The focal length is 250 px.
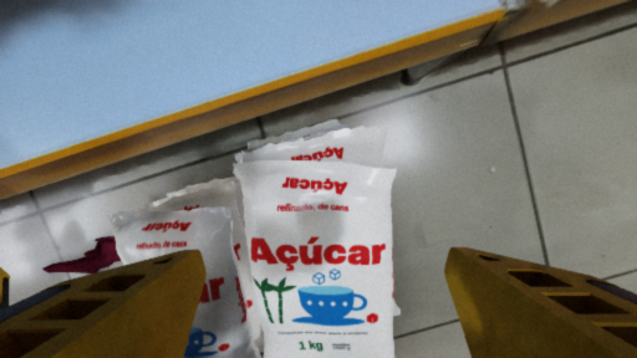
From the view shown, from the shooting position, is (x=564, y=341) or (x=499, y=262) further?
(x=499, y=262)

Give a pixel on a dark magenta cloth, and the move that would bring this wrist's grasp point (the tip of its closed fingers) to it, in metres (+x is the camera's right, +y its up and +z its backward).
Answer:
(110, 255), offset (-0.381, -0.109, -0.355)

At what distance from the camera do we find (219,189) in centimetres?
30.3

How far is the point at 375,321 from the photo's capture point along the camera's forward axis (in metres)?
0.24

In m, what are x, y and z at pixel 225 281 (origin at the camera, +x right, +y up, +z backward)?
(-0.099, -0.109, -0.263)

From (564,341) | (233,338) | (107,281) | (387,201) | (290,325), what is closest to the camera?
(564,341)

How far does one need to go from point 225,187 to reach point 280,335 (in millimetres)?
174

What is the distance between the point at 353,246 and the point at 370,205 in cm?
4.2

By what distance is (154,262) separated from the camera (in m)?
0.08

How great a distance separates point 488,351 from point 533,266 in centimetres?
2.7

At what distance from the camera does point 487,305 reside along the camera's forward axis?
0.232 ft

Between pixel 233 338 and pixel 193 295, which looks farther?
pixel 233 338

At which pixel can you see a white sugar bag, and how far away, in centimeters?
(346, 301), 23.9 centimeters

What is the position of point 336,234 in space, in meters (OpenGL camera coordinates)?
(0.016, -0.050, -0.225)

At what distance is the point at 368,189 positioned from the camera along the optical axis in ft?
0.73

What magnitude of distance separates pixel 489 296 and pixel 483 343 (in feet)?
0.05

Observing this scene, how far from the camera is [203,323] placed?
0.872ft

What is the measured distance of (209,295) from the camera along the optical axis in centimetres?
26.0

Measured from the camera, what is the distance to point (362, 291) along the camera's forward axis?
23.6cm
